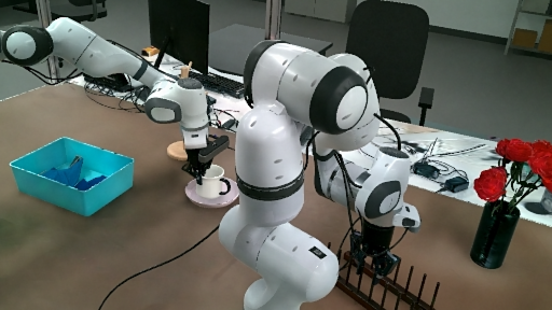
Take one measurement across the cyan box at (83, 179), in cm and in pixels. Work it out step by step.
Actual size ≈ 35.9 cm
Edges: (18, 158), (123, 192)
Size in pixels = √((123 − 18)² + (192 − 158)²) = 110 px
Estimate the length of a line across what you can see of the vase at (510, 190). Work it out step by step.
Actual size ≈ 39.5 cm
Edges: (470, 257), (540, 141)
Size in pixels = √((540 − 470)² + (257 − 141)²) = 135 px
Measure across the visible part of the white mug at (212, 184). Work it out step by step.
Actual size ≈ 10.1 cm
Edges: (201, 196), (222, 175)
Size in pixels = √((222 − 201)² + (196 − 175)²) = 30 px
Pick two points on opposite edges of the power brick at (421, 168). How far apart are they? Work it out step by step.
Actual size ≈ 9.6 cm
Edges: (413, 166), (438, 173)
Size in pixels = √((438 − 413)² + (173 − 166)²) = 26 px
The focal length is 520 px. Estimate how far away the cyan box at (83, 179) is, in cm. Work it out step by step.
Distance = focal length × actual size / size in pixels = 520 × 35.9 / 110 = 169.7 cm
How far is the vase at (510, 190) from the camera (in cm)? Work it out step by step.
Distance = focal length × actual size / size in pixels = 520 × 39.5 / 135 = 152.1 cm
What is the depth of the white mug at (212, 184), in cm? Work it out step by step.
Distance = focal length × actual size / size in pixels = 520 × 10.1 / 30 = 175.1 cm
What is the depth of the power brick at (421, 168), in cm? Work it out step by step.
Distance = focal length × actual size / size in pixels = 520 × 9.6 / 26 = 192.0 cm
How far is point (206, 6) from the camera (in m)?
2.254
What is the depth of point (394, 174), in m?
1.115
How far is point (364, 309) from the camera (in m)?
1.337
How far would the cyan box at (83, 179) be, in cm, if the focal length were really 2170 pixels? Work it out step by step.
Distance = focal length × actual size / size in pixels = 2170 × 35.9 / 110 = 708.2 cm
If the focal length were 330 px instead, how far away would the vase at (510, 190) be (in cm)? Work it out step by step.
Distance = focal length × actual size / size in pixels = 330 × 39.5 / 135 = 96.6 cm
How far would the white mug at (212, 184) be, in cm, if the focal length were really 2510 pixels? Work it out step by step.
Distance = focal length × actual size / size in pixels = 2510 × 10.1 / 30 = 845.0 cm
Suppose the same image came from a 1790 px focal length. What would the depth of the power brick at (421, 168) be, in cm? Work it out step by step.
Distance = focal length × actual size / size in pixels = 1790 × 9.6 / 26 = 660.9 cm
